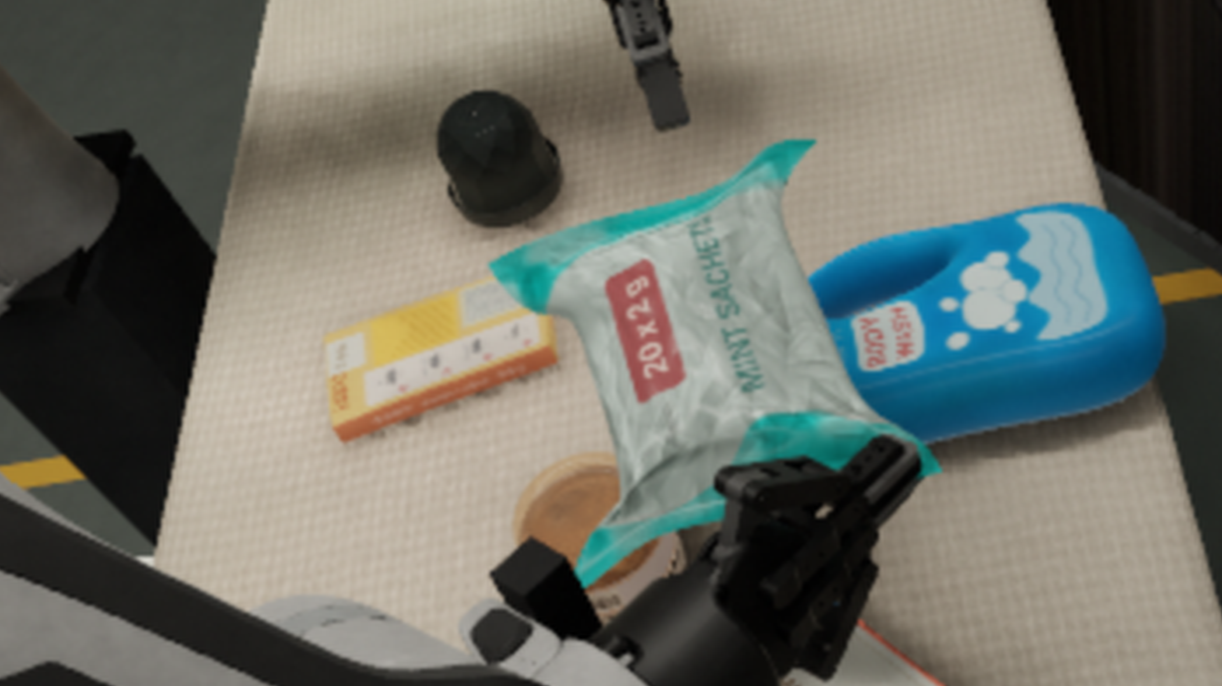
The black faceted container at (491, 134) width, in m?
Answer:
0.070
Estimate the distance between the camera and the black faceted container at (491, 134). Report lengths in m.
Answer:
1.021
